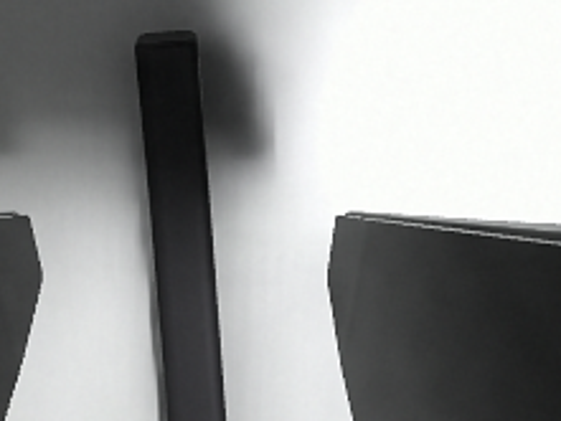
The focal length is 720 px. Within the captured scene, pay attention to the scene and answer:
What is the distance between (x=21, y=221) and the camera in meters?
0.081

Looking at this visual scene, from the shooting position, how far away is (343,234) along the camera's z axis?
83 millimetres

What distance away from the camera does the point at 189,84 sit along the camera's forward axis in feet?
0.319

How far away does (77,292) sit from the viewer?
0.120 m

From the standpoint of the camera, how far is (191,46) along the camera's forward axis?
9.5 cm

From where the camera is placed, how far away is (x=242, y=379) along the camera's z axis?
5.08 inches

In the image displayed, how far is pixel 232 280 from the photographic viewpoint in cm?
12.1
